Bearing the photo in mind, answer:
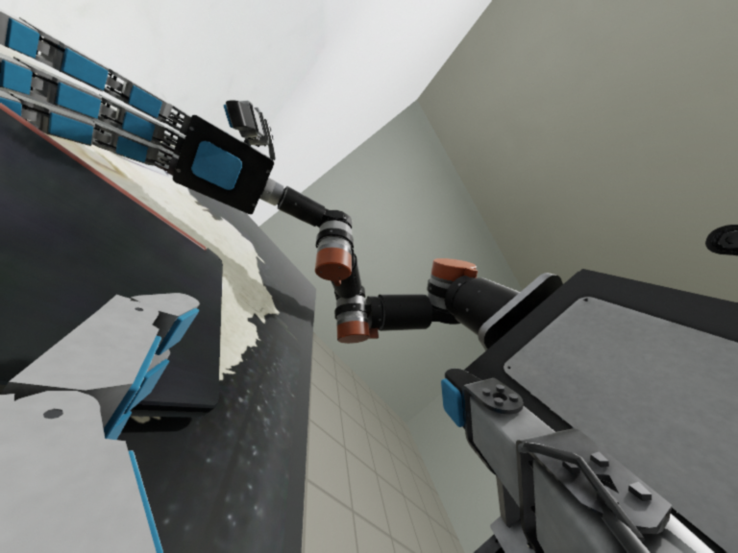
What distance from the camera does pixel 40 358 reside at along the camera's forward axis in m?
0.061

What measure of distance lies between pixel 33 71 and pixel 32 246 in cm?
21.8

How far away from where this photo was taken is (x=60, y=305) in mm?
139

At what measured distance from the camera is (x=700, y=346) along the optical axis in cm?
23.9

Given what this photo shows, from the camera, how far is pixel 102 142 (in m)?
0.289

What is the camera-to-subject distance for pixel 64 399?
5.6cm

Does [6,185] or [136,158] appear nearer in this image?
[6,185]

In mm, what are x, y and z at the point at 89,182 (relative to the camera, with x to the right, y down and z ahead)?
(-289, -97, 234)

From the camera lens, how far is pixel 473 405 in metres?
0.117

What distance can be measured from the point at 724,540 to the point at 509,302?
0.947ft

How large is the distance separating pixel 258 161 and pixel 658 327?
1.922 feet

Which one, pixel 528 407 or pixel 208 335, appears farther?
pixel 528 407

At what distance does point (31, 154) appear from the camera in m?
0.198

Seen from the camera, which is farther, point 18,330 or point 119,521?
point 18,330

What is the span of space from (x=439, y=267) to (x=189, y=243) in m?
0.557

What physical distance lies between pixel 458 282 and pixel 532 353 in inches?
10.97

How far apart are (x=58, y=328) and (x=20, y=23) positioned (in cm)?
28.1

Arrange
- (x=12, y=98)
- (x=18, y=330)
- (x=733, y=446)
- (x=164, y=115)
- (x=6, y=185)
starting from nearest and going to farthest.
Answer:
1. (x=18, y=330)
2. (x=6, y=185)
3. (x=733, y=446)
4. (x=12, y=98)
5. (x=164, y=115)

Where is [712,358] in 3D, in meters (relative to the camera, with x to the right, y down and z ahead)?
(0.346, 0.083, 0.228)

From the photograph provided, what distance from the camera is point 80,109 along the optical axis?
253 mm

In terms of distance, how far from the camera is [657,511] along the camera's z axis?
57 millimetres

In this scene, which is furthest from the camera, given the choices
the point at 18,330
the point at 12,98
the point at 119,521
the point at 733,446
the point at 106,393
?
the point at 12,98

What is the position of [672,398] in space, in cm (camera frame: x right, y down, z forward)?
(30.0, 12.1, 22.4)
